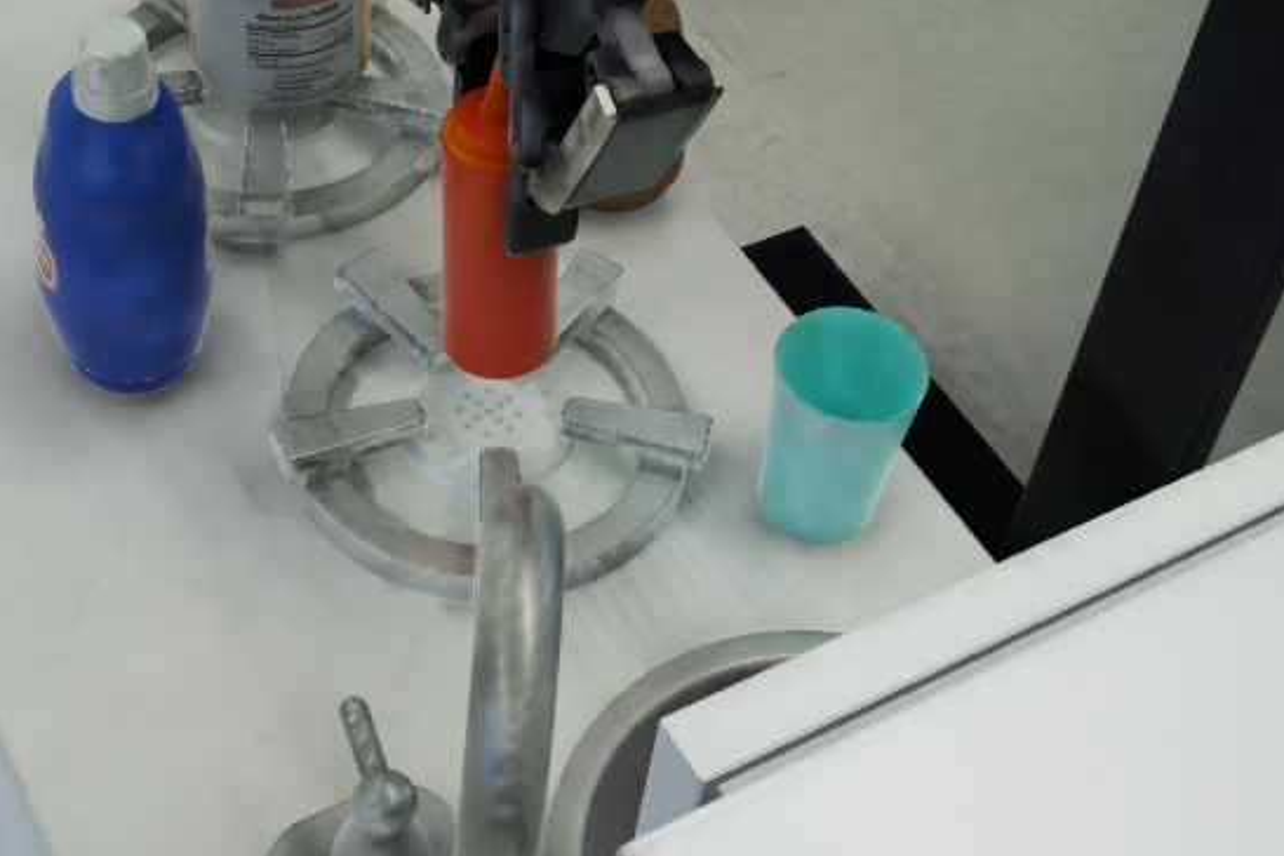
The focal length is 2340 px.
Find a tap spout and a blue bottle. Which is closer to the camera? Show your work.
Tap spout: pixel (523, 610), depth ≈ 52.2 cm
Blue bottle: pixel (146, 309), depth ≈ 72.3 cm
Compare the depths: 52.2 < 72.3
Answer: tap spout
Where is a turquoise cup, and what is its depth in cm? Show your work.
Position in the image: (826, 459)
Edges: (828, 545), (859, 308)
Apparent size = √((859 - 828)² + (545 - 308)²) = 239 px
True size ≈ 7.8 cm
Depth = focal length × true size / apparent size = 2340 × 7.8 / 239 = 76.4 cm
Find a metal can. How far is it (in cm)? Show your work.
Position in the image: (295, 38)
Edges: (191, 30), (369, 30)
Apparent size = 369 - 191 = 178 px
True size ≈ 6.1 cm
Depth = focal length × true size / apparent size = 2340 × 6.1 / 178 = 80.2 cm
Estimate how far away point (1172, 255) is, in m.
1.006
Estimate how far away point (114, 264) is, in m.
0.711
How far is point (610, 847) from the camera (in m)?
0.698
